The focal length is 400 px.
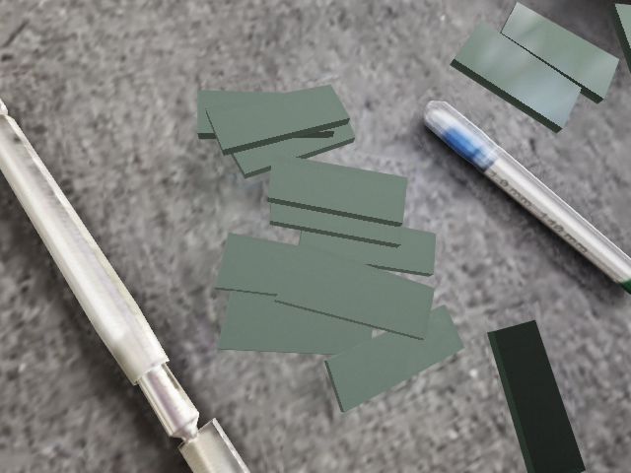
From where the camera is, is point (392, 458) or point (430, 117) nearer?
point (392, 458)

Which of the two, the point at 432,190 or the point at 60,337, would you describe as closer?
the point at 60,337

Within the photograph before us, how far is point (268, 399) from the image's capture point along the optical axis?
158mm

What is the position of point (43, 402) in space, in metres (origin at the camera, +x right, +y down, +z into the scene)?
(-0.100, 0.061, 0.146)

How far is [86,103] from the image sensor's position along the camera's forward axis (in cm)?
18.8

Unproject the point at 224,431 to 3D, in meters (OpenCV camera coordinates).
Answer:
(-0.035, 0.075, 0.152)

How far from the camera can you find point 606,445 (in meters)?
0.175

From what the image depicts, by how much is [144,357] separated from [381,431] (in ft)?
0.319

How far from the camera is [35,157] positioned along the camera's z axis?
0.535ft

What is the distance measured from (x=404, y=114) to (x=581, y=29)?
156 mm

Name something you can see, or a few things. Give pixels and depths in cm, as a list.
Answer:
- wide strip (554, 102): 23.1 cm
- dark strip (549, 438): 16.6 cm
- marker pen (495, 169): 20.0 cm

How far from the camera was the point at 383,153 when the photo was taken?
0.207 m

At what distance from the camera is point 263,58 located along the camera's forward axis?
0.214 metres

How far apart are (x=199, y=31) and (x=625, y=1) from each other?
0.982 feet

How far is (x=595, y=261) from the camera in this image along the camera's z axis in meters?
0.196

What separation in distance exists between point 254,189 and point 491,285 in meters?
0.123

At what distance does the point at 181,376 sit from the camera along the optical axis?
0.156m

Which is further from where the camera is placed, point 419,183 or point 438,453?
point 419,183
